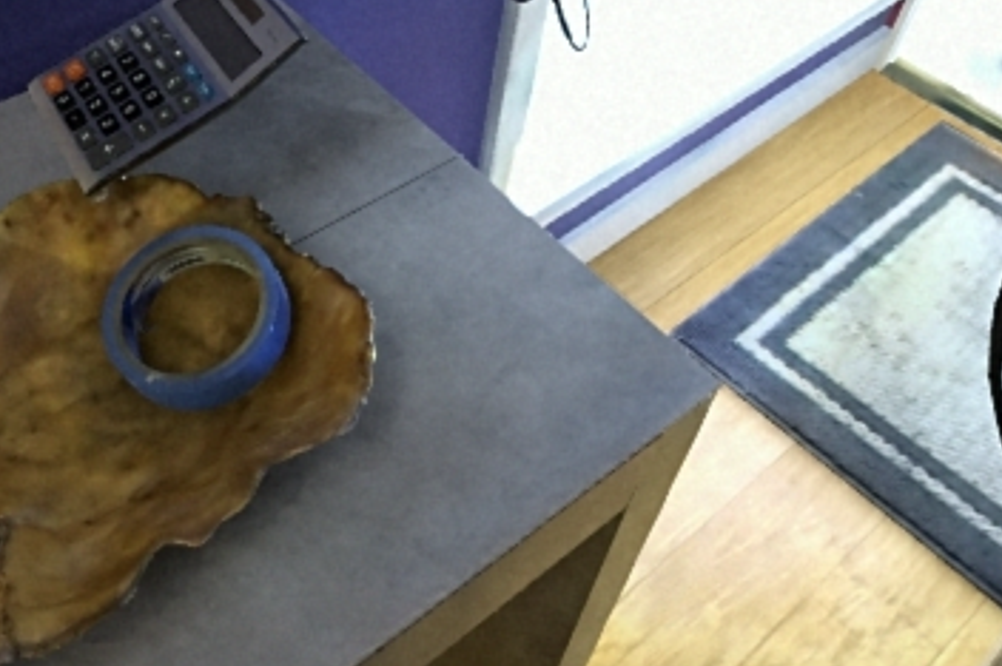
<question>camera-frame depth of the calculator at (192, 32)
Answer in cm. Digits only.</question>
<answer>61.1</answer>
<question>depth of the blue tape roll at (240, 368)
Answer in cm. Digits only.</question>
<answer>53.3</answer>
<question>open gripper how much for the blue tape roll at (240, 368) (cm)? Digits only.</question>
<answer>9.5</answer>
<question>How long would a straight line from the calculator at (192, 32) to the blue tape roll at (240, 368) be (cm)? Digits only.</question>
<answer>19.8</answer>
